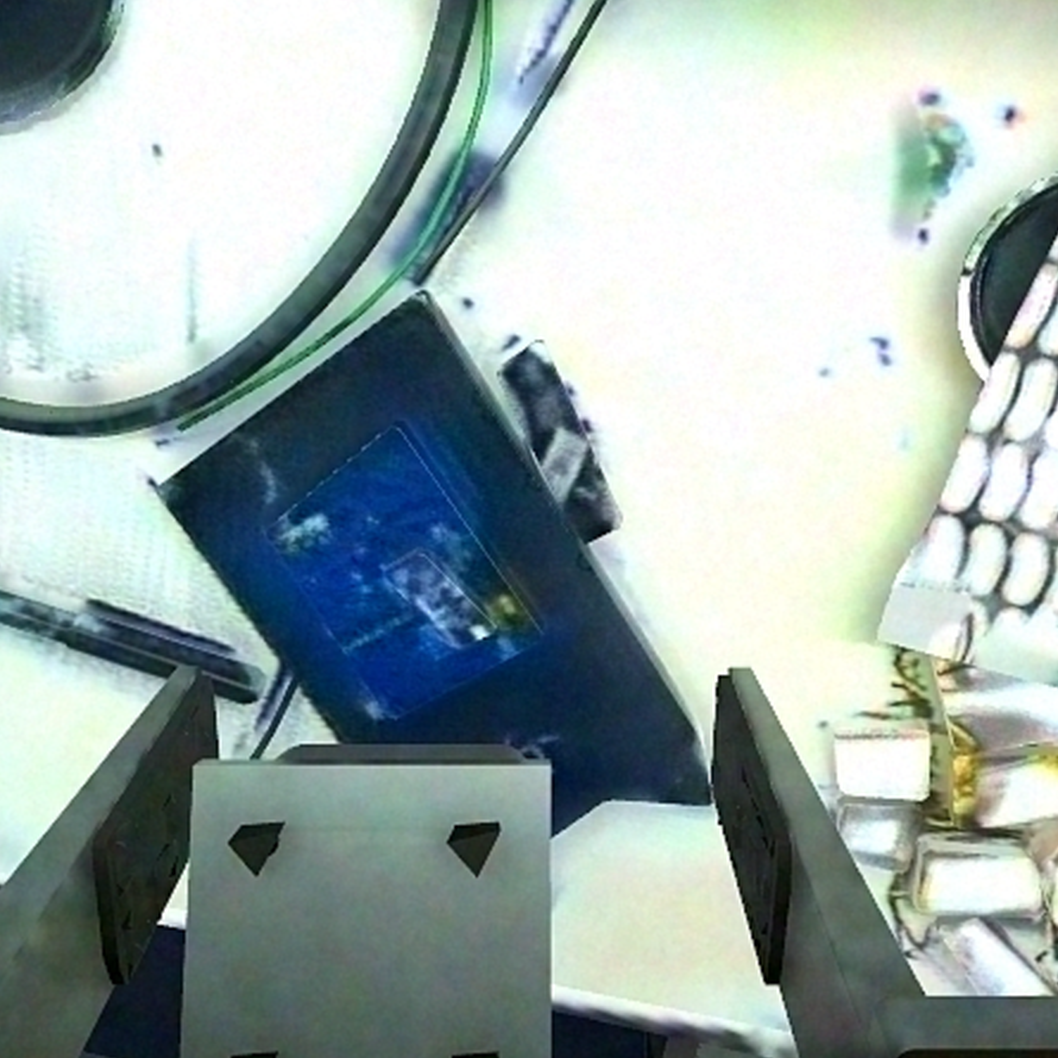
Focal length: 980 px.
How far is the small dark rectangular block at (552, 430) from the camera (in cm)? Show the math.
Actual size ≈ 5.0 cm
Endpoints: (518, 353), (600, 537)
Size in pixels = √((600 - 518)² + (537 - 353)²) = 201 px
Distance from the camera = focal length × actual size / size in pixels = 980 × 5.0 / 201 = 24.4 cm
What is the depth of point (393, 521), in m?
0.235
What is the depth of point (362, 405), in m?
0.235
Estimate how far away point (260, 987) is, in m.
0.072
